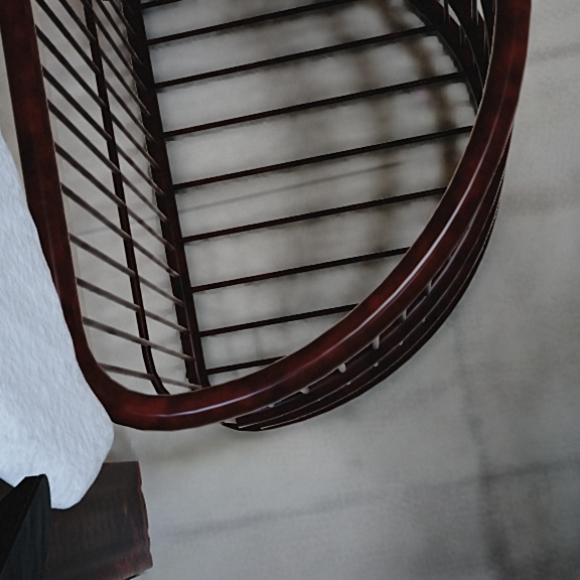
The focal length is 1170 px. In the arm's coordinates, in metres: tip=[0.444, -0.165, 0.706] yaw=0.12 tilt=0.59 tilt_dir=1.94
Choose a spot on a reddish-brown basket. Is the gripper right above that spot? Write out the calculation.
Reddish-brown basket: pixel (429, 266)
Where the gripper would land: (440, 449)
Error right in the picture ≈ 0.001 m
Error up in the picture ≈ 0.078 m
Picture right, in the arm's axes = (cos(yaw), sin(yaw)) = (cos(0.12), sin(0.12)) = (0.993, 0.120)
Picture up, in the arm's axes = (-sin(yaw), cos(yaw)) = (-0.120, 0.993)
Move = error right · picture right + error up · picture up = 0.001 · (0.993, 0.120) + 0.078 · (-0.120, 0.993) = (-0.008, 0.078) m
Goal = tip + move = (0.444, -0.165) + (-0.008, 0.078) = (0.436, -0.087) m
Length of the move = √((-0.008)² + 0.078²) = 0.078 m
Lined up (within 0.02 m)? 0.078 ≥ 0.02, so no
